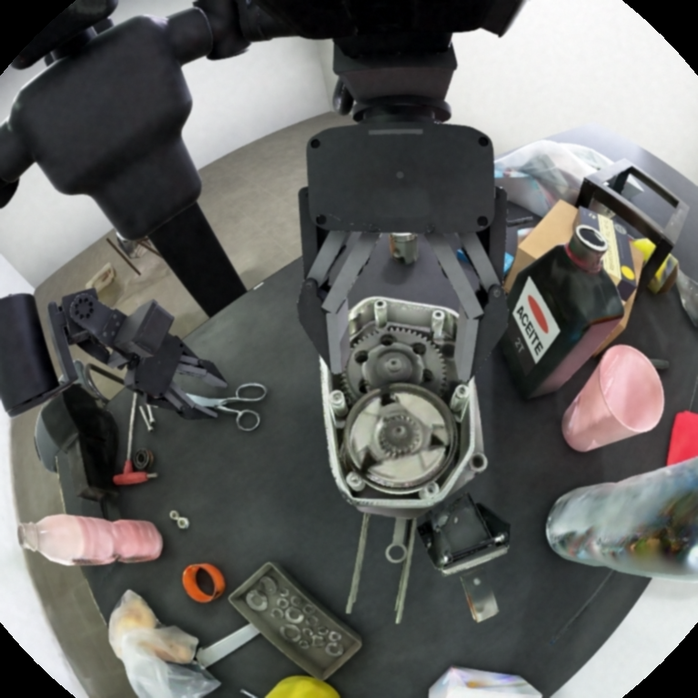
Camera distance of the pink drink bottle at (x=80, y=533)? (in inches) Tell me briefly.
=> About 7.6 inches from the camera.
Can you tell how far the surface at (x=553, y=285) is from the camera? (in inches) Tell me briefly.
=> 9.5 inches, roughly.
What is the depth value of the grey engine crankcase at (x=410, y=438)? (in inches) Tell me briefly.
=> About 8.2 inches.
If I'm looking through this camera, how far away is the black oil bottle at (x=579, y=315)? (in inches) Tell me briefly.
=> The camera is 8.2 inches from the black oil bottle at (x=579, y=315).
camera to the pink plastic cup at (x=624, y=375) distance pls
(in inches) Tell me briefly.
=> I'd say 9.9 inches.
